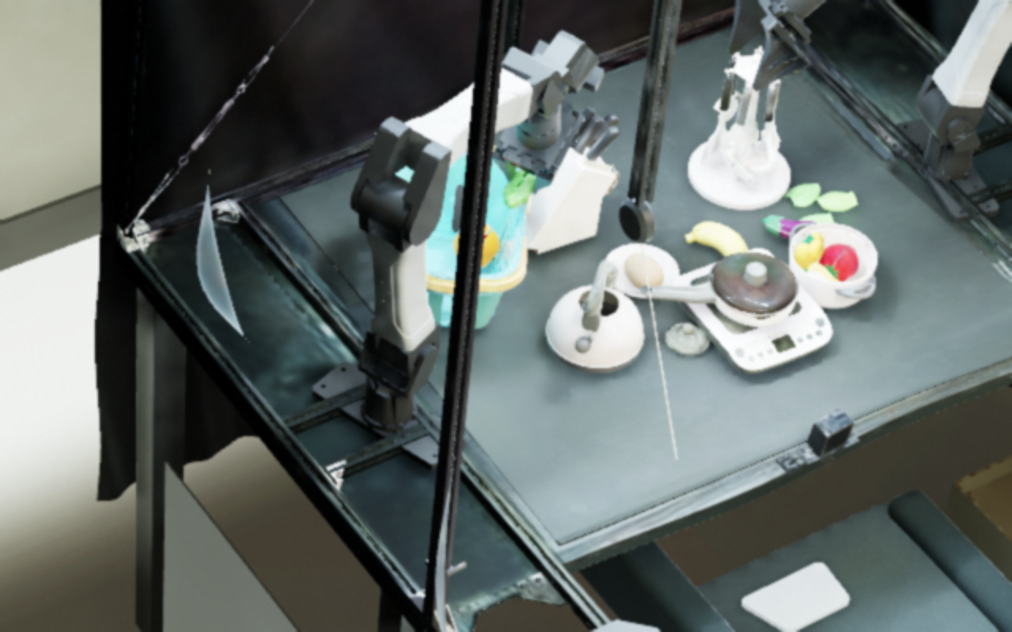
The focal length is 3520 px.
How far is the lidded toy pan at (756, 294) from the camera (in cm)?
460.0
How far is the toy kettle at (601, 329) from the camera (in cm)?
452.0
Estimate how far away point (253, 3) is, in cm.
447.5
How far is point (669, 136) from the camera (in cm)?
484.8
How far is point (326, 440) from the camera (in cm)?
438.6
